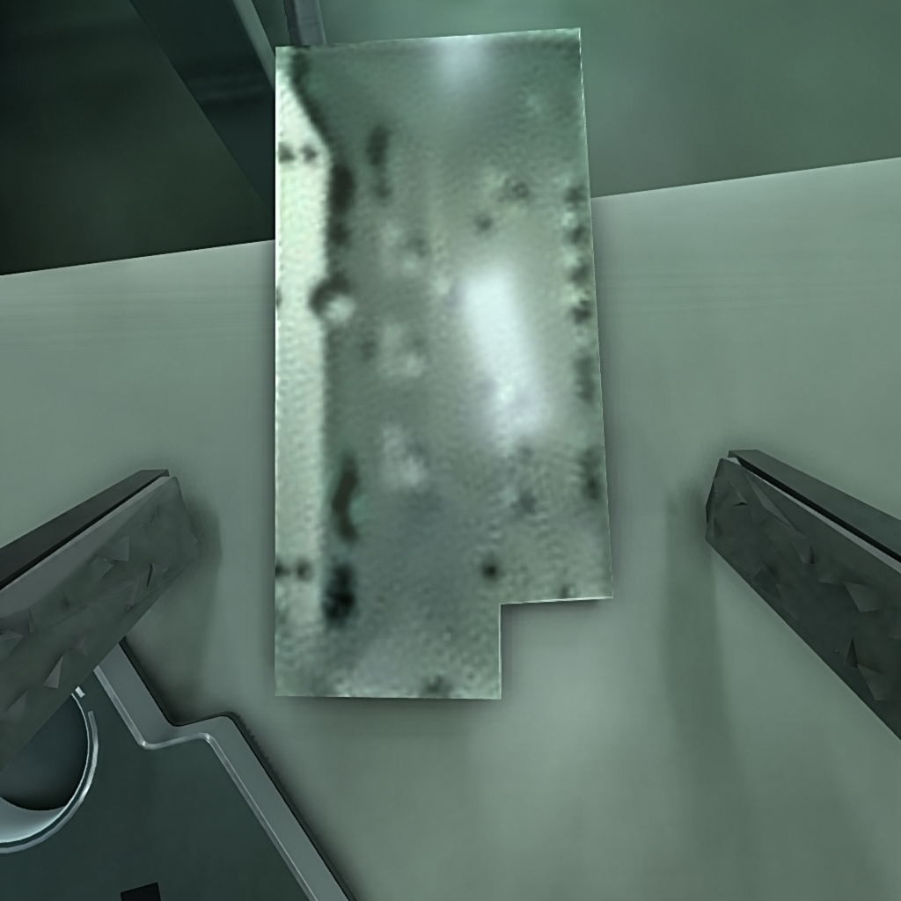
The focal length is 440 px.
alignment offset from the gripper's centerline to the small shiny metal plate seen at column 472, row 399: right 4 mm, up 15 mm
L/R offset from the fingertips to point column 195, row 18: left 150 mm
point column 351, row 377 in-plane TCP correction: left 17 mm, up 18 mm
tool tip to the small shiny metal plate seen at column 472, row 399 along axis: 13 mm
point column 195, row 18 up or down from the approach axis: up
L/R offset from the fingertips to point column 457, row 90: right 2 mm
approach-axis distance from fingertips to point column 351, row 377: 15 mm
